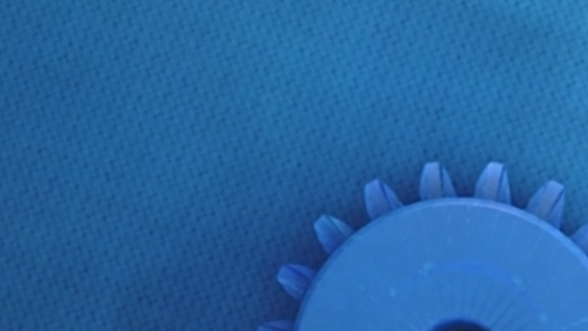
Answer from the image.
What is the distance between the blue gear located at [437, 243] and pixel [547, 100], measured point to point in inches? Answer in JSON.
Answer:
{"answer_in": 2.3}
Is pixel [534, 149] nearer the camera than pixel [422, 283] is? Answer in JSON.
Answer:
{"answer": false}
Is pixel [414, 286] nearer the camera than pixel [547, 100], or is it the reverse? Answer in JSON.
Answer:
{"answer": "pixel [414, 286]"}
Figure out whether pixel [382, 40] or the blue gear located at [437, 243] is nearer the camera. Answer in JSON.
Answer:
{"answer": "blue gear located at [437, 243]"}
Estimate, in the real 3D scene, the distance from pixel [422, 283] to pixel [534, 149]. In inches, please. Answer in JSON.
Answer:
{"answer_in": 2.2}
How far is pixel [355, 54] from where the picture was taken in inches? Answer in JSON.
Answer:
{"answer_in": 10.6}
